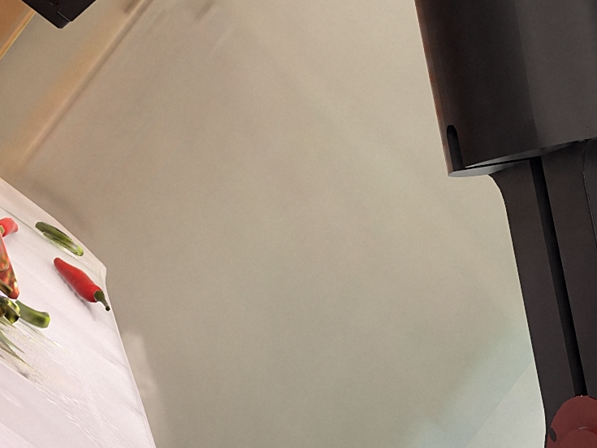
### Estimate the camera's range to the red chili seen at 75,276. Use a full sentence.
By my estimate, the red chili seen at 75,276 is 0.875 metres from the camera.

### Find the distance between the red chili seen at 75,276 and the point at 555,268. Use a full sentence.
The segment joining the red chili seen at 75,276 and the point at 555,268 has a length of 0.508 metres.

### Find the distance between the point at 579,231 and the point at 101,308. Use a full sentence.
The point at 579,231 and the point at 101,308 sit about 0.537 metres from each other.

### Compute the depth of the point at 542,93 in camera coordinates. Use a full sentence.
The point at 542,93 has a depth from the camera of 0.374 metres.

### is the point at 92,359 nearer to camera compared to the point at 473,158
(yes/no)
no

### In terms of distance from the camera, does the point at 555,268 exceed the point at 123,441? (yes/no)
no

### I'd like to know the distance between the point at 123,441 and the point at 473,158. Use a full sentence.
A string stretched from the point at 123,441 to the point at 473,158 would measure 0.252 metres.

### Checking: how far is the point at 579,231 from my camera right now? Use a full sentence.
The picture puts the point at 579,231 at a depth of 0.384 metres.

